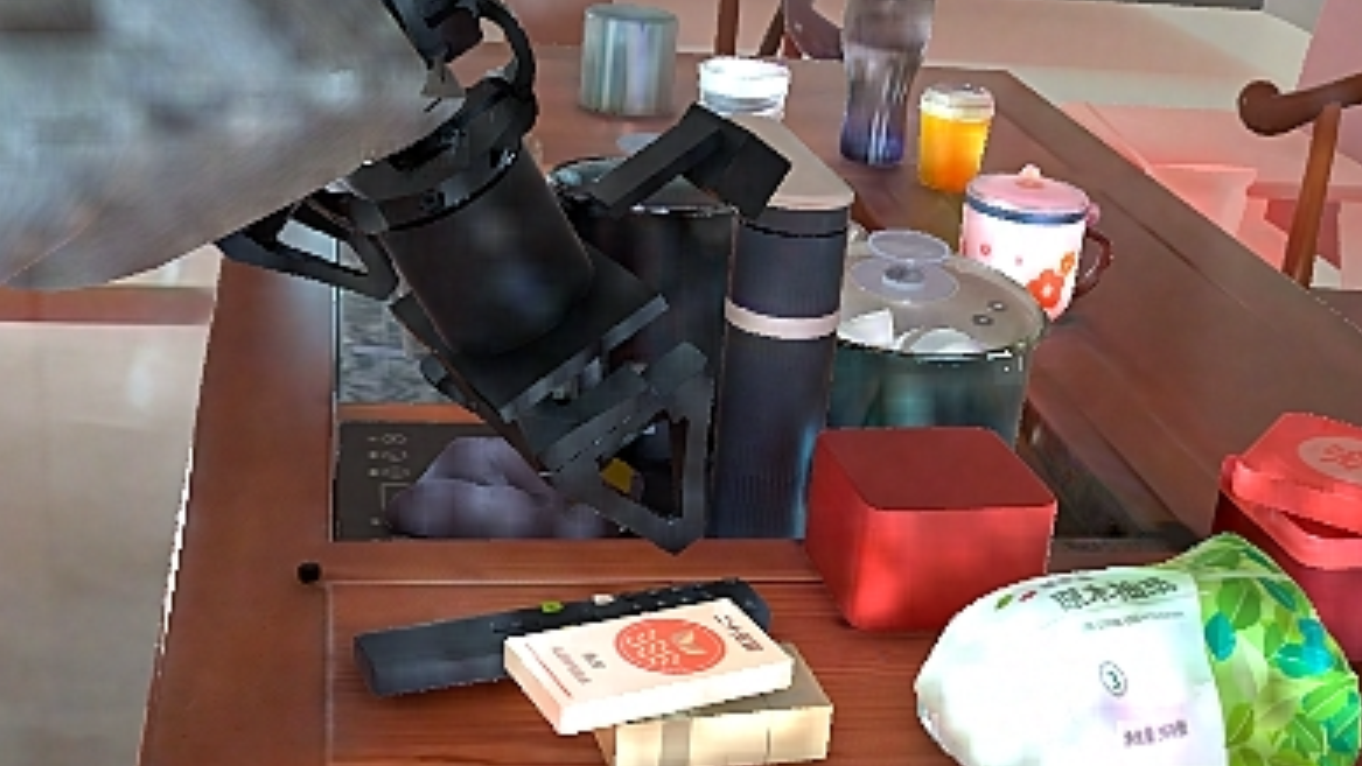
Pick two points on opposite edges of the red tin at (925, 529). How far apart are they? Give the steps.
Actual size ≈ 12.1 cm
Endpoints: (806, 529), (1053, 529)
Apparent size = 1053 − 806 = 247 px
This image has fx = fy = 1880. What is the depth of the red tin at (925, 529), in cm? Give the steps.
Distance from the camera = focal length × actual size / apparent size = 1880 × 12.1 / 247 = 92.1 cm
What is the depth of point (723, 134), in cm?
64.7
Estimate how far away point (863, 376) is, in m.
0.98
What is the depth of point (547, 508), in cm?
95.0
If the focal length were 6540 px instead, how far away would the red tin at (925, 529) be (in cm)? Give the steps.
Distance from the camera = focal length × actual size / apparent size = 6540 × 12.1 / 247 = 320.4 cm
